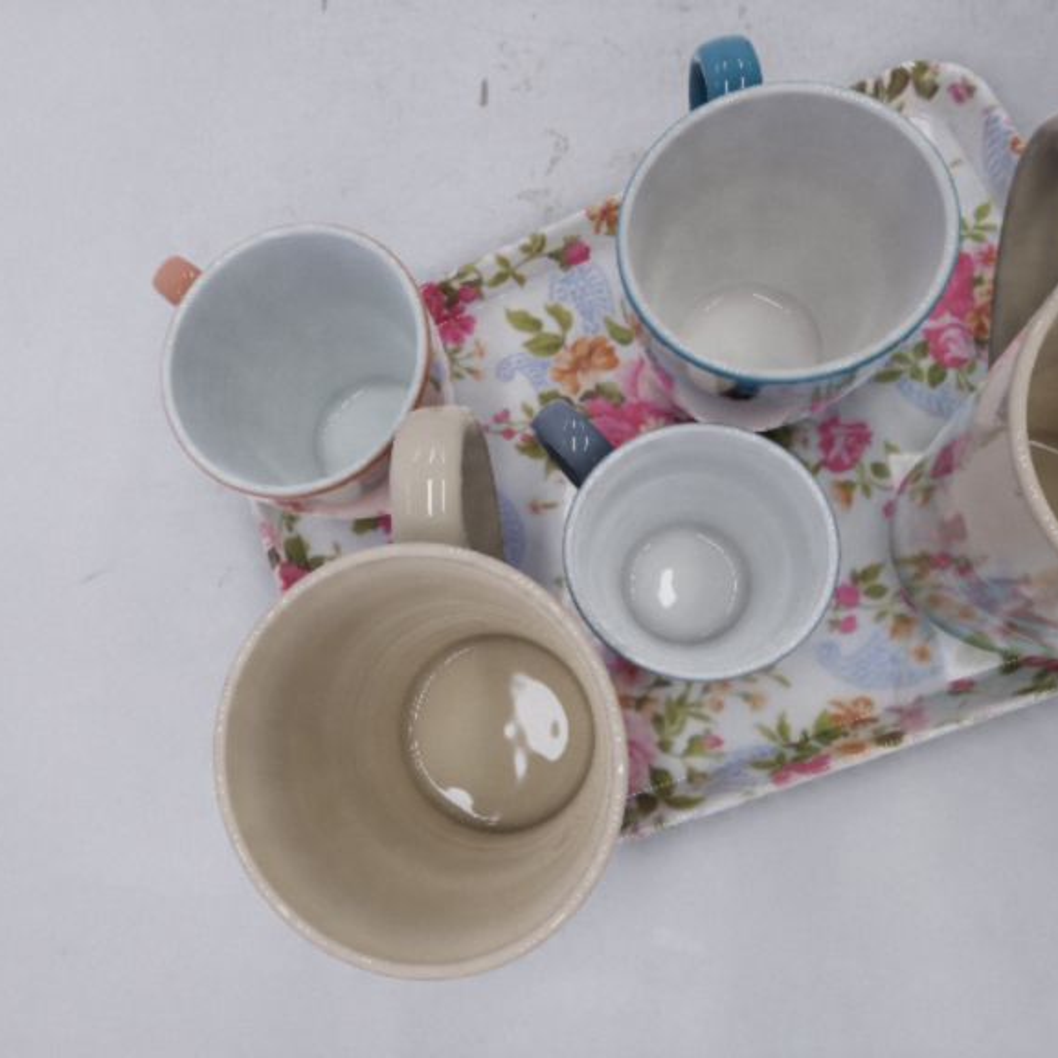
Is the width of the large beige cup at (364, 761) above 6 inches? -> Nope
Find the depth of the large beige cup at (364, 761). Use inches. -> 11.6 inches
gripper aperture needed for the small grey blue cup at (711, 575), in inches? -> 2.7 inches
